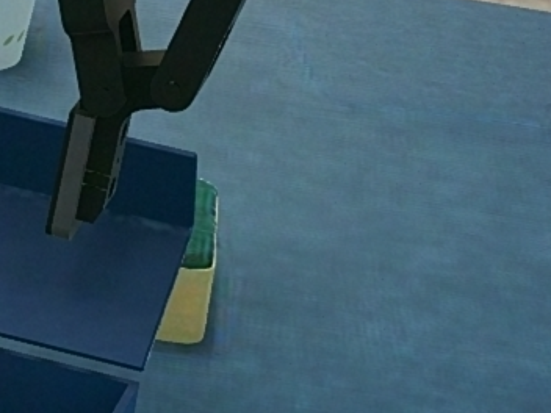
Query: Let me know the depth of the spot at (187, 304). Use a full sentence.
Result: The camera sees the spot at (187, 304) at a depth of 33.8 inches.
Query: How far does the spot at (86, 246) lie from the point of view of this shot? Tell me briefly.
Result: The scene depth at the spot at (86, 246) is 30.8 inches.
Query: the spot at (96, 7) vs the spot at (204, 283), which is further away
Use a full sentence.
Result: Of the spot at (96, 7) and the spot at (204, 283), the one with the larger depth is the spot at (204, 283).
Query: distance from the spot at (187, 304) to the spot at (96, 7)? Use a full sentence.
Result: A string stretched from the spot at (187, 304) to the spot at (96, 7) would measure 7.5 inches.
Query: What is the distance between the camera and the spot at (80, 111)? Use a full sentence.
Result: The distance between the camera and the spot at (80, 111) comes out to 27.8 inches.
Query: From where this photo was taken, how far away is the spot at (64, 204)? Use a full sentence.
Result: Measured from the camera, the spot at (64, 204) is 28.1 inches away.
